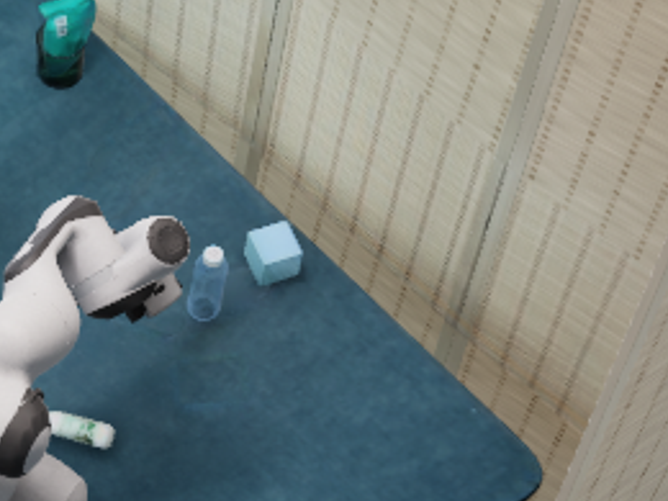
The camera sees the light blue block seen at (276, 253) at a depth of 3.92 m.
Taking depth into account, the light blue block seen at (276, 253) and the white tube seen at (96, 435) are 0.44 m apart.
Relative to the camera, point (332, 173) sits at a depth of 4.23 m.
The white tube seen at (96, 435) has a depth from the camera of 3.74 m.
